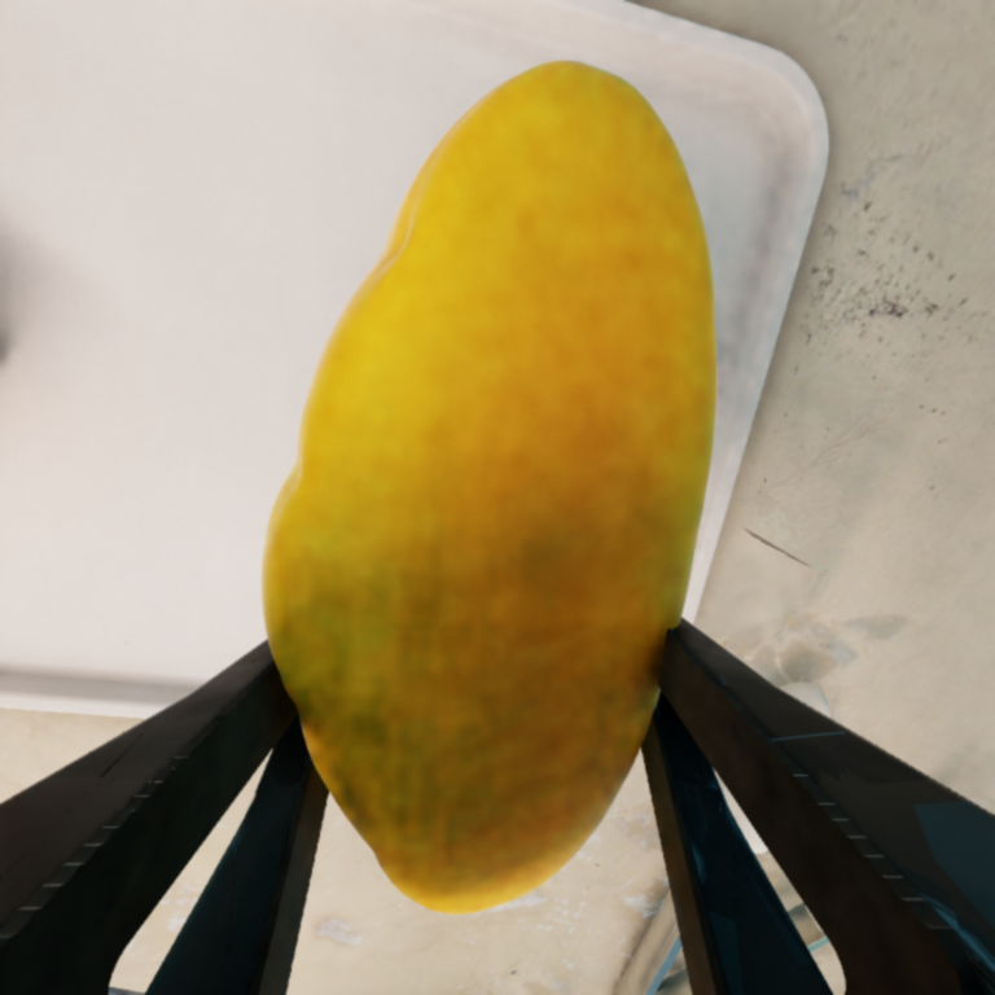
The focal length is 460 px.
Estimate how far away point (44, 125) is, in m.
0.139
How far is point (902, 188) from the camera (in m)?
0.172
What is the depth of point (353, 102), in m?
0.145
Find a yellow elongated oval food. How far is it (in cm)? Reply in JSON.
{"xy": [547, 524], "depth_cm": 5.5}
